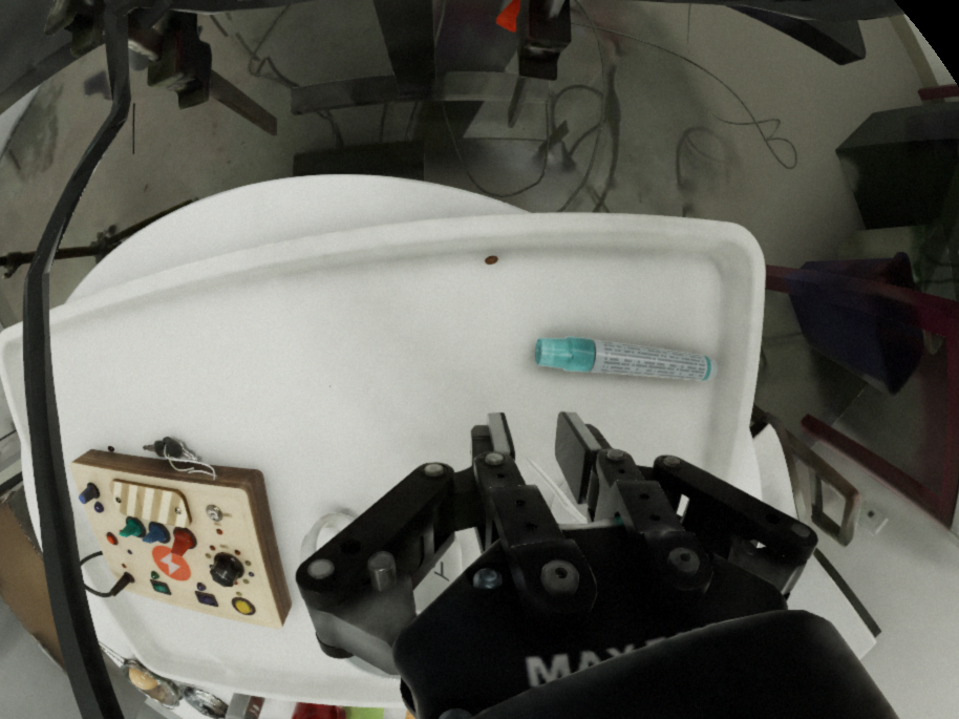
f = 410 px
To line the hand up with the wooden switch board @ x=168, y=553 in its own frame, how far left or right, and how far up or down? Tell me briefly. Move 27.3 cm to the left and 14.9 cm down.
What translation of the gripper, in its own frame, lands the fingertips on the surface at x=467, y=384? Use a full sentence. It's 2.2 cm to the left, 1.2 cm down and 9.9 cm forward.
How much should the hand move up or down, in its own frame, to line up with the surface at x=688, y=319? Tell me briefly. Move the gripper 3.7 cm up.
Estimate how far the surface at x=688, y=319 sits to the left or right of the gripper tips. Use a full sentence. The off-center distance of the surface at x=688, y=319 from the gripper centerline is 13.3 cm to the right.
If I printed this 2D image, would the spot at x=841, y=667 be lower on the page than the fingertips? Yes.
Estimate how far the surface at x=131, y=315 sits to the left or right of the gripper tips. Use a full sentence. The off-center distance of the surface at x=131, y=315 from the gripper centerline is 27.3 cm to the left.
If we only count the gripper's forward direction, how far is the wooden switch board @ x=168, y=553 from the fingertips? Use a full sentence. Measured along the approach axis, the fingertips are short of the wooden switch board @ x=168, y=553 by 6.1 cm.
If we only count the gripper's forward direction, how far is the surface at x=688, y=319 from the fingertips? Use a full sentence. Along the tool axis, the surface at x=688, y=319 sits beyond the tool tip by 10.3 cm.
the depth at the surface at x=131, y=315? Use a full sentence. From the viewpoint of this photo, the surface at x=131, y=315 is 24.4 cm away.
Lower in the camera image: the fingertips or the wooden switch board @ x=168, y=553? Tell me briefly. The wooden switch board @ x=168, y=553 is lower in the camera image.
